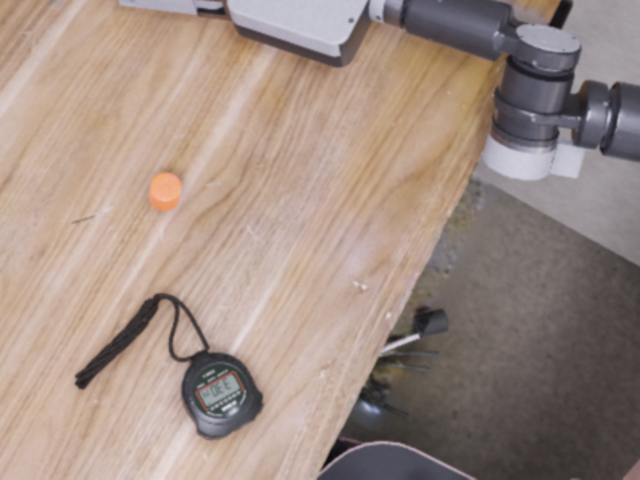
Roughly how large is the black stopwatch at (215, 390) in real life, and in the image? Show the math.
Actual size ≈ 7.2 cm
Edge pixels: (195, 354), (238, 430)
Apparent size = √((238 - 195)² + (430 - 354)²) = 87 px
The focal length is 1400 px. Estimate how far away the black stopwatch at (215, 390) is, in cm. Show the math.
Depth = focal length × actual size / apparent size = 1400 × 7.2 / 87 = 115.9 cm
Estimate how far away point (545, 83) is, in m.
1.157
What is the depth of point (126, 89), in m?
1.265
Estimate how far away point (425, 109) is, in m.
1.319
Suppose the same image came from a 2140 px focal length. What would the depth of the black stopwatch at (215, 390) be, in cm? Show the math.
Depth = focal length × actual size / apparent size = 2140 × 7.2 / 87 = 177.1 cm
